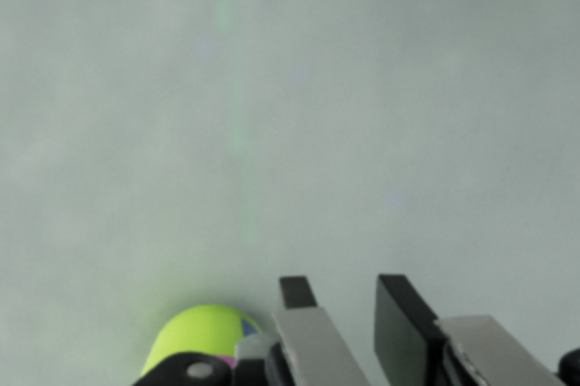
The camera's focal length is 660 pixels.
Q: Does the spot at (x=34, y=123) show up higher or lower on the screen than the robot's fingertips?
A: higher
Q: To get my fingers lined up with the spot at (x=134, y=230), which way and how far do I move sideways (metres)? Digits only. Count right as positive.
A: -0.06
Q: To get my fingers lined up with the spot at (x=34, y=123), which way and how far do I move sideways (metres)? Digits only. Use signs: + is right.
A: -0.09
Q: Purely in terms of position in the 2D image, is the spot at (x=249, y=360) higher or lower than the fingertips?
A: lower
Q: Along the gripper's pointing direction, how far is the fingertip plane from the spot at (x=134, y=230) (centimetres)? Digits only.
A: 5
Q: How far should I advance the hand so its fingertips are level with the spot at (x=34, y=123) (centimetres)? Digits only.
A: 5
